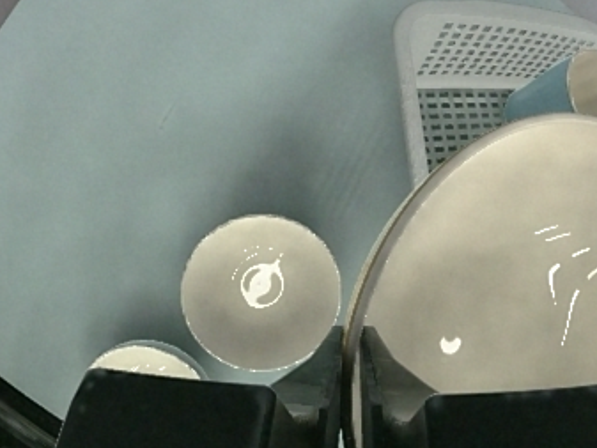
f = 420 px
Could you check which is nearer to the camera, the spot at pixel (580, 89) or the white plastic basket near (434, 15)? The white plastic basket near (434, 15).
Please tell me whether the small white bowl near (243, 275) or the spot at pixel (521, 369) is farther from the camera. The small white bowl near (243, 275).
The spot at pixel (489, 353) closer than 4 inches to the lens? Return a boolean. False
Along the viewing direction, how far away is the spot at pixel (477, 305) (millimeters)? 192 millimeters.
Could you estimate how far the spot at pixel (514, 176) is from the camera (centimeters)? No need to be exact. 17 centimeters.
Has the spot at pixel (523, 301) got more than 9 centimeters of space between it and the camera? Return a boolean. True
